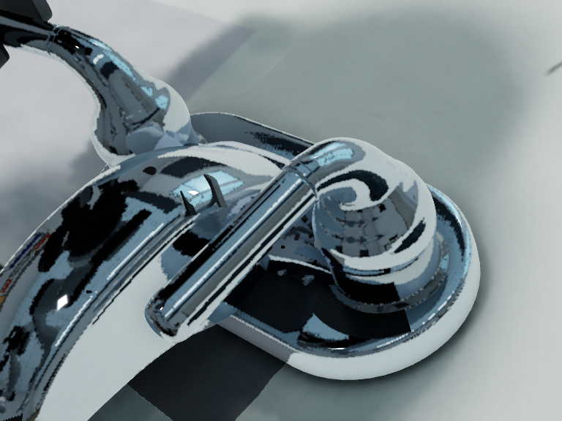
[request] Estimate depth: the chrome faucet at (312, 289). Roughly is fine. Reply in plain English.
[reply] The camera is 26 cm from the chrome faucet at (312, 289).
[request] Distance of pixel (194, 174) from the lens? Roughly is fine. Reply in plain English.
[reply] Maybe 25 cm.
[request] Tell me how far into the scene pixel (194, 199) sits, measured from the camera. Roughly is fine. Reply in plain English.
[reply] 24 cm, roughly.
